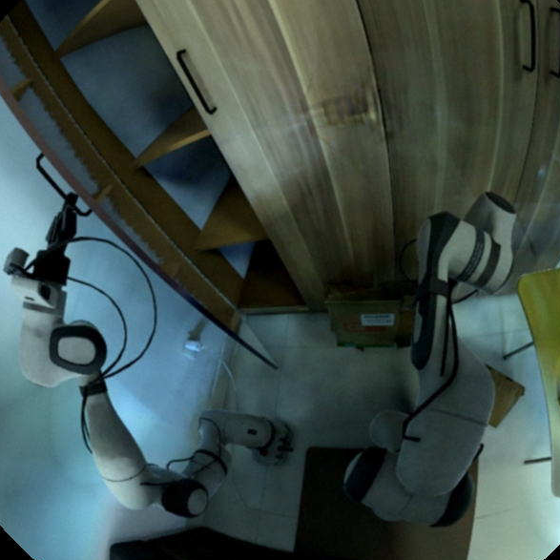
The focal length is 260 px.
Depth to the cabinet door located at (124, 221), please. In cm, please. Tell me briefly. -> Roughly 50.7 cm from the viewpoint.
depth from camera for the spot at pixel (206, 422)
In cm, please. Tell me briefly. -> The spot at pixel (206, 422) sits about 73.3 cm away.
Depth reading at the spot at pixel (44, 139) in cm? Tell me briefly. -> The camera is 27.2 cm from the spot at pixel (44, 139).
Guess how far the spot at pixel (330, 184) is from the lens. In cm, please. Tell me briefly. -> That's 64.6 cm.
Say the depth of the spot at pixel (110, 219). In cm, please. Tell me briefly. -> 43.1 cm or so.
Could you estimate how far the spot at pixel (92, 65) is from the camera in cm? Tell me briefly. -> It's roughly 50.8 cm from the lens.
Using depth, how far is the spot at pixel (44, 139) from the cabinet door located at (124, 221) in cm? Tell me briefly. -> The distance is about 26.2 cm.
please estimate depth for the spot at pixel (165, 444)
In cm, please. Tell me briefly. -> 82.9 cm from the camera.
